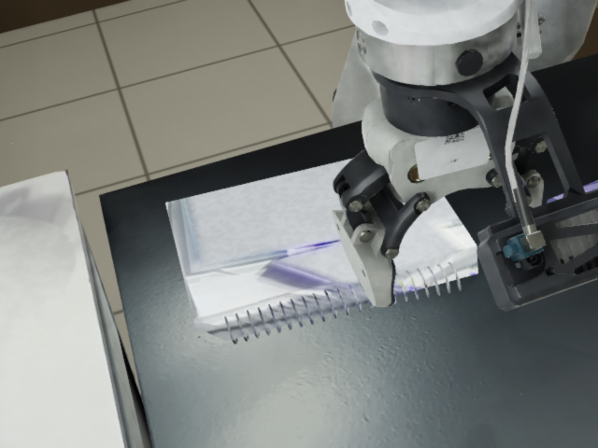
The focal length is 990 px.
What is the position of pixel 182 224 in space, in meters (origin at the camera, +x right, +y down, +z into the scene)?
(-0.090, 0.000, 0.771)

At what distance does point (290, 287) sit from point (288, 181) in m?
0.136

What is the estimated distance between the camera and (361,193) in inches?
19.99

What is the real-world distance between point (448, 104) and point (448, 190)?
63mm

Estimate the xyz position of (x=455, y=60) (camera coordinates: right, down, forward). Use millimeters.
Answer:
(69, -72, 438)

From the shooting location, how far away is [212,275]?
0.712 m

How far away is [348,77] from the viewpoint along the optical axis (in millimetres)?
1281

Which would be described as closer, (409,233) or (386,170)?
(386,170)

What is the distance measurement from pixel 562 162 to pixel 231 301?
12.01 inches

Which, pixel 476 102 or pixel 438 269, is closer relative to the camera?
pixel 476 102

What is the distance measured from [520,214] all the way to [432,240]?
0.982 ft

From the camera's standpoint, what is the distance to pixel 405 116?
479 mm

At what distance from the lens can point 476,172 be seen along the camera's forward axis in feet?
1.688

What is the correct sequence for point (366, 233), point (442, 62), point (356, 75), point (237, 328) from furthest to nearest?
1. point (356, 75)
2. point (237, 328)
3. point (366, 233)
4. point (442, 62)

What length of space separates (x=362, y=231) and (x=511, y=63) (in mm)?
121

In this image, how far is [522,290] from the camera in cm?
42.3

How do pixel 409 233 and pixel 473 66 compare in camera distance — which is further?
pixel 409 233

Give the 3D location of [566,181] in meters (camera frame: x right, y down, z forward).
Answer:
(0.119, -0.019, 0.440)

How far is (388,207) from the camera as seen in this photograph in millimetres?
520

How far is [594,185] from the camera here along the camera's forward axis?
76.7 cm

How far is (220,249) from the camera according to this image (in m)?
0.737

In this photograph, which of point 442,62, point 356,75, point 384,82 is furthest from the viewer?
point 356,75
